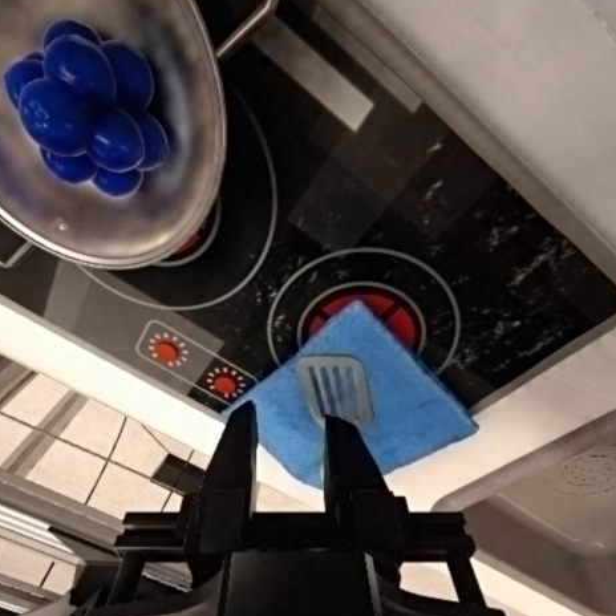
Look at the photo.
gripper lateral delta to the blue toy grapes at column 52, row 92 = left: 6.5 cm
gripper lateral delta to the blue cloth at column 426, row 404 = right: 7.0 cm
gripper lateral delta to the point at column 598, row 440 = right: 16.2 cm
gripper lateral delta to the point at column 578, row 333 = right: 12.7 cm
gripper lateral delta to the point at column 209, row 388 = left: 4.8 cm
